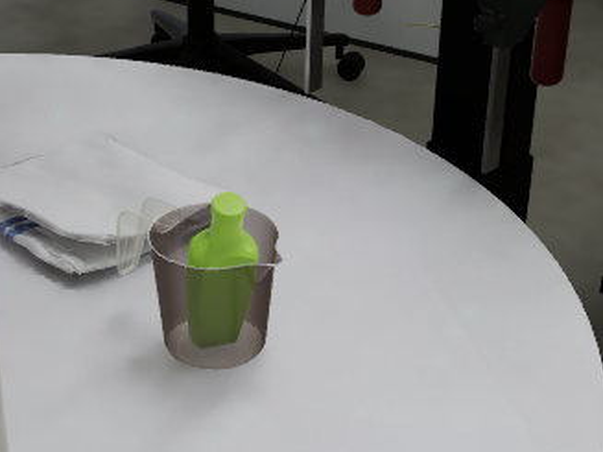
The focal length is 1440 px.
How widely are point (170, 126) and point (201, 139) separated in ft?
0.12

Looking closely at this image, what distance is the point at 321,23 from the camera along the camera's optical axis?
1.27 meters

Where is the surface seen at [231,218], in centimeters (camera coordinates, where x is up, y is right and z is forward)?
(0.4, -4.1, 84.6)

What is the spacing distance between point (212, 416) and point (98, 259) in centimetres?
18.3

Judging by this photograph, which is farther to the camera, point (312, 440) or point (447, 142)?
point (447, 142)

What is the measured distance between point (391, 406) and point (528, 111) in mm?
453

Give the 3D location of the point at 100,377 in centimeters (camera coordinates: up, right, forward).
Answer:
(-9.6, -12.8, 91.0)

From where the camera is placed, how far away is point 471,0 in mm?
1227

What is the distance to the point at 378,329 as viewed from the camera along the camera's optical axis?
3.163ft

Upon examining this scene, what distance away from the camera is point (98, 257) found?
101.2 cm

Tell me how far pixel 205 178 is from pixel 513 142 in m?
0.29

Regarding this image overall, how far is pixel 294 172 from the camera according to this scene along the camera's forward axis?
3.786ft

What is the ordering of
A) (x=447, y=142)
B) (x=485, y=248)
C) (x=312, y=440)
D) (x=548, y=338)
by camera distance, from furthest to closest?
(x=447, y=142), (x=485, y=248), (x=548, y=338), (x=312, y=440)

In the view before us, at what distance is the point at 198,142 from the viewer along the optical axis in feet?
3.92

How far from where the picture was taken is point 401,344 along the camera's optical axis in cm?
95.0

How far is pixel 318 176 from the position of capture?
3.770ft

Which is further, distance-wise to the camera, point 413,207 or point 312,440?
point 413,207
